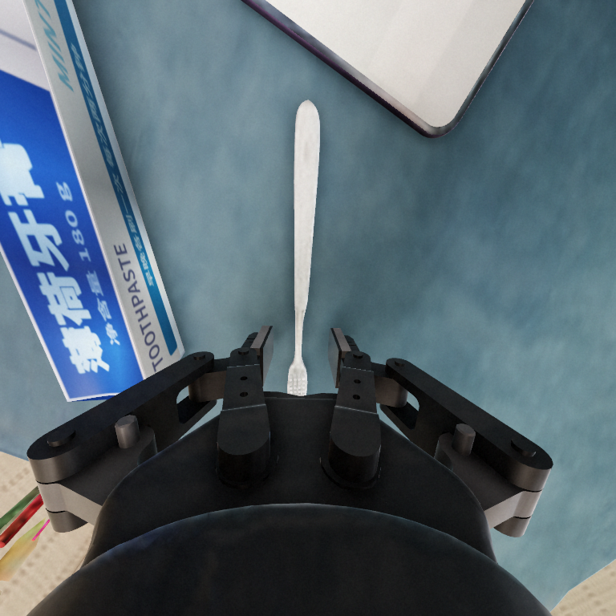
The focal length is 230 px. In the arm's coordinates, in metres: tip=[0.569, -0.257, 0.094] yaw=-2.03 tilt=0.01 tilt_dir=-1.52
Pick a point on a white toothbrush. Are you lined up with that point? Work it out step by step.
White toothbrush: pixel (307, 176)
Where the gripper would land: (301, 337)
Error right in the image ≈ 0.000 m
Error up in the image ≈ 0.100 m
Image right, in the arm's axes = (cos(yaw), sin(yaw)) = (cos(-2.03), sin(-2.03)) = (-0.443, -0.896)
Image up, in the arm's axes = (-sin(yaw), cos(yaw)) = (0.896, -0.443)
Move = error right × image right + error up × image up = 0.000 × (-0.443, -0.896) + 0.100 × (0.896, -0.443) = (0.090, -0.044) m
Goal = tip + move = (0.569, -0.257) + (0.090, -0.044) = (0.659, -0.301) m
Length of the move = √(0.090² + (-0.044)²) = 0.100 m
Lined up (within 0.02 m)? 0.100 ≥ 0.02, so no
